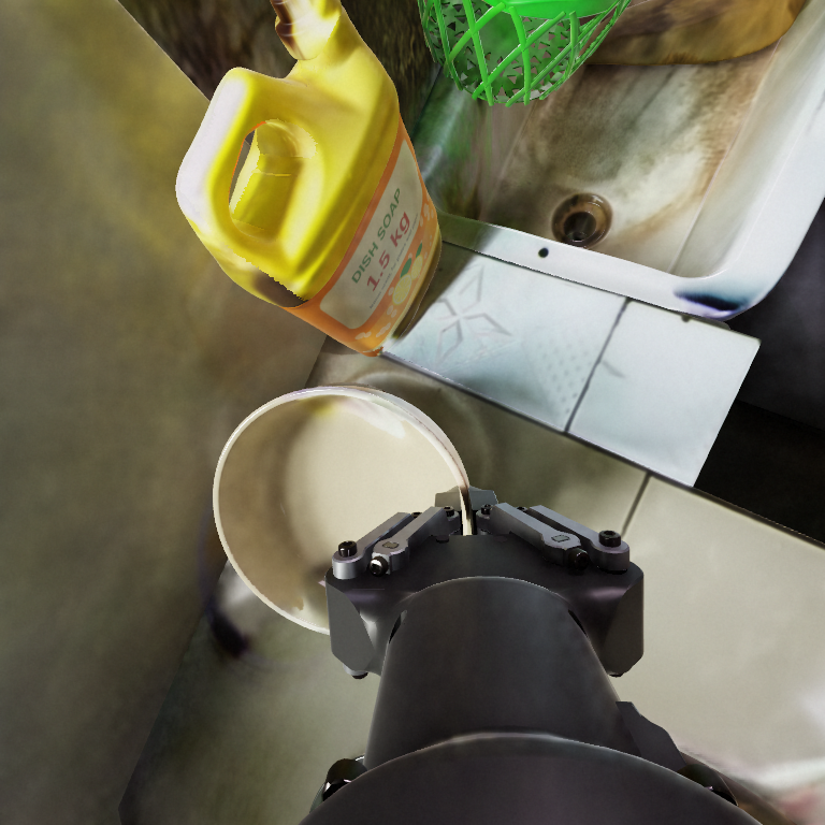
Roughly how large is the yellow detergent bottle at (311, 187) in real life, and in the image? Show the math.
Physical size ≈ 21.9 cm
Edge pixels: (240, 67), (400, 335)
Size in the image = sqrt((400 - 240)^2 + (335 - 67)^2) = 312 px
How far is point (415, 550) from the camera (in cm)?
12.9
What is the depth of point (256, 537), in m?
0.254
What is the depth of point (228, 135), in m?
0.177
